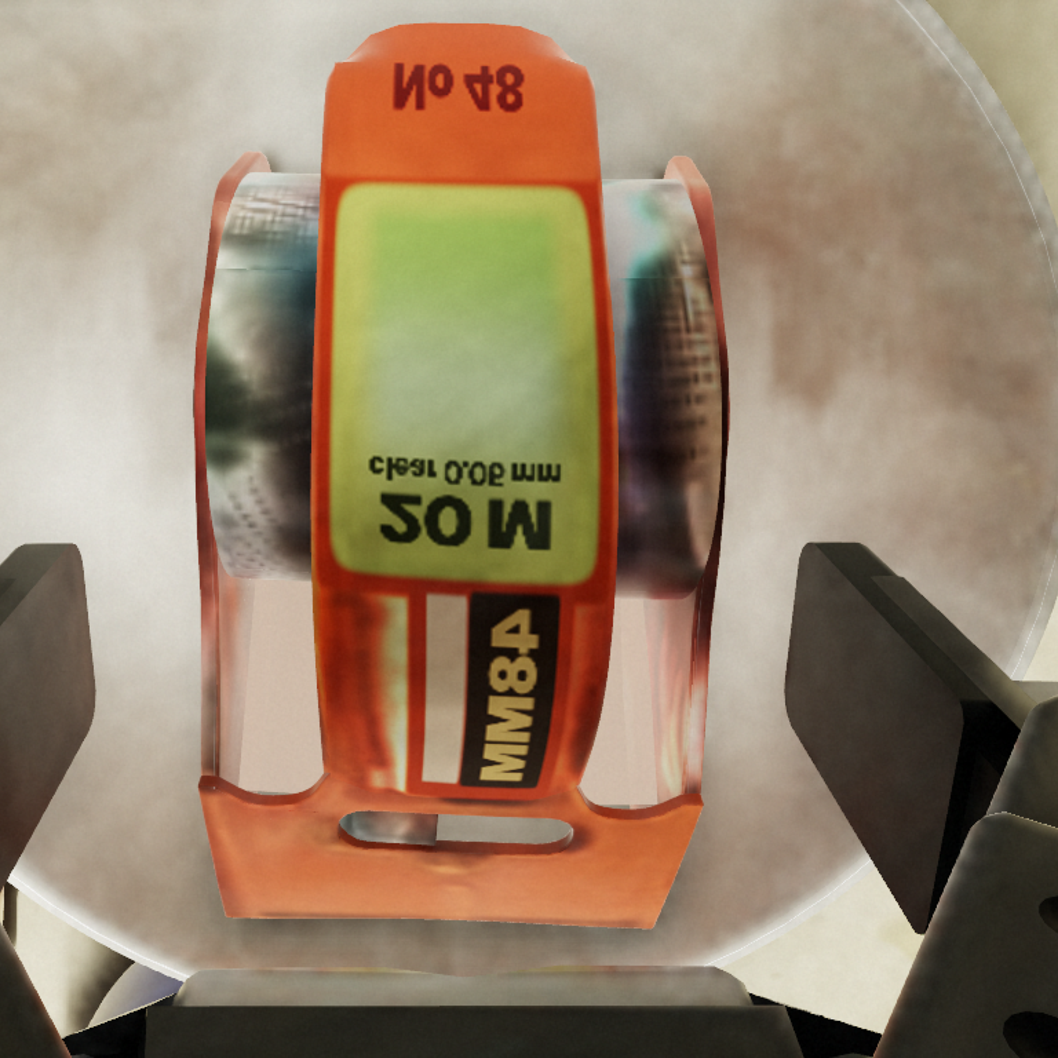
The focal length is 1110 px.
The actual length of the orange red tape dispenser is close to 10.2 centimeters.
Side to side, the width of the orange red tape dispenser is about 5.2 centimeters.
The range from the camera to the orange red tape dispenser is 9.8 centimeters.
